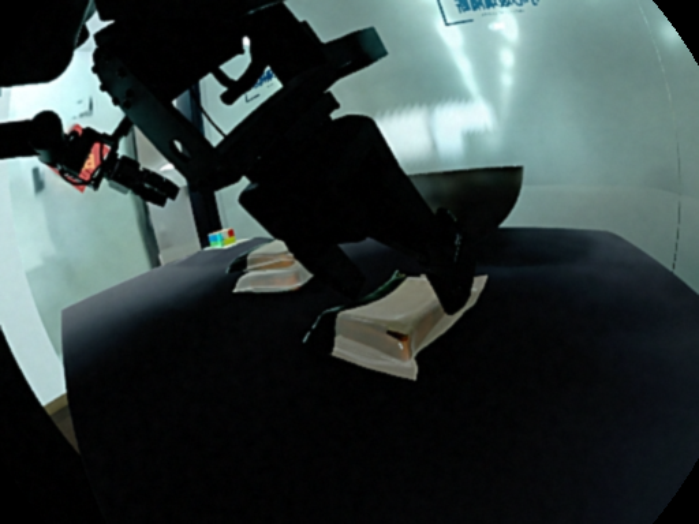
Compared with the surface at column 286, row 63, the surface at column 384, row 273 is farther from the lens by 27.1 cm.
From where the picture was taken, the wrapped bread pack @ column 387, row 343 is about 19.3 cm away.
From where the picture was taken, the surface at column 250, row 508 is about 9.4 cm away.
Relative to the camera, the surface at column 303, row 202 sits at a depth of 12.9 cm.
